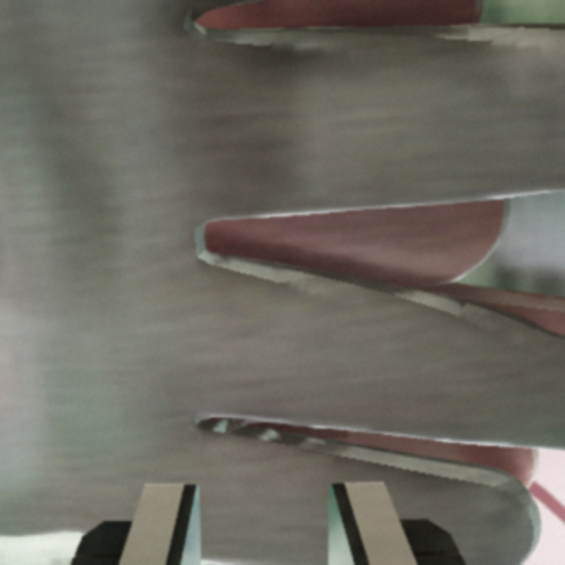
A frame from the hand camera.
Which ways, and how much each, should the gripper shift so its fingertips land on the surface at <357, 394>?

The three-part move needed to put the fingertips on the surface at <357, 394> is 2 cm right, 1 cm up and 5 cm forward.

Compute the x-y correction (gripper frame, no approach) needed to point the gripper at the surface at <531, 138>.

Pointing the fingers straight at the surface at <531, 138> calls for a shift of 4 cm right and 5 cm up.

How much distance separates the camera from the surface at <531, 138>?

The surface at <531, 138> appears at a camera distance of 17 cm.

